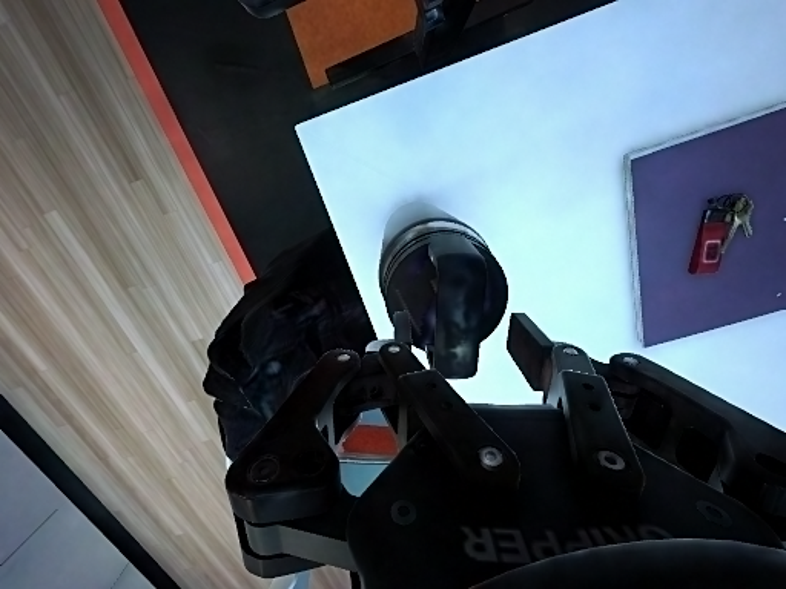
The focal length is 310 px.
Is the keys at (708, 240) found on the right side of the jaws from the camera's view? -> Yes
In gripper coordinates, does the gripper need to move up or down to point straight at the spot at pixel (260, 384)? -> Down
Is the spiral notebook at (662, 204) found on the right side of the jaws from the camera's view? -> Yes
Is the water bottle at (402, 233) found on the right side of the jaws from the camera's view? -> No
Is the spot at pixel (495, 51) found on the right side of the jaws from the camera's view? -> Yes
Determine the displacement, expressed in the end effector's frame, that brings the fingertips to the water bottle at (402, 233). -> 27 mm to the left, 38 mm up, 66 mm forward
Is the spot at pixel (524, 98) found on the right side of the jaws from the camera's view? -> Yes
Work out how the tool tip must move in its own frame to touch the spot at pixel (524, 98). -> 117 mm to the right, 160 mm up, 266 mm forward
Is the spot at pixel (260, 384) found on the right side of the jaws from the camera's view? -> No
